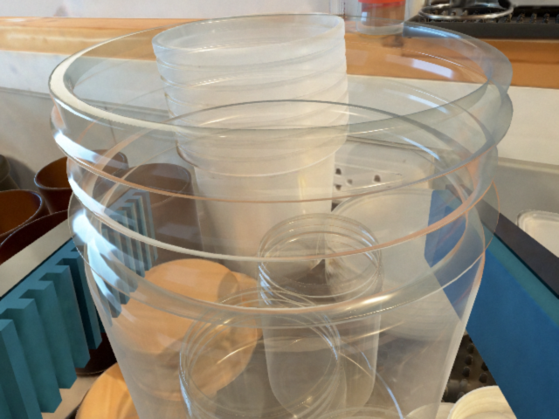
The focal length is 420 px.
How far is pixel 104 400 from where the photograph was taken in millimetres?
222

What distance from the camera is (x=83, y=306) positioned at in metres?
0.062

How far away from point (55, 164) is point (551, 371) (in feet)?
1.233

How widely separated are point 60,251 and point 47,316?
1.1cm

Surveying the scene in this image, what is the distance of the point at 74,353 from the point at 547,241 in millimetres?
309

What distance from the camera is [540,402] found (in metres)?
0.046

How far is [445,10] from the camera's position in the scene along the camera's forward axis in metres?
0.354

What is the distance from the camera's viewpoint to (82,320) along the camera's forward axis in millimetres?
63

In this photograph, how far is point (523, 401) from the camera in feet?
0.164

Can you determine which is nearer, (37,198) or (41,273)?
(41,273)

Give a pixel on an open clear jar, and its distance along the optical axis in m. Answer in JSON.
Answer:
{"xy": [329, 229], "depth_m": 0.037}

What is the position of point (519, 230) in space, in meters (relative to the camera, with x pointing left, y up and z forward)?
(-0.037, -0.003, 0.065)

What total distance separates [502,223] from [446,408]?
17.5cm

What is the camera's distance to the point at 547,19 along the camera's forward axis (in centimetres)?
29.1

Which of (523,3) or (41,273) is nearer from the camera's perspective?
(41,273)

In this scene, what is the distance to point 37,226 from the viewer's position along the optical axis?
268 millimetres

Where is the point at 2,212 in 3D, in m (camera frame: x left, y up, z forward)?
(0.206, -0.002, 0.310)
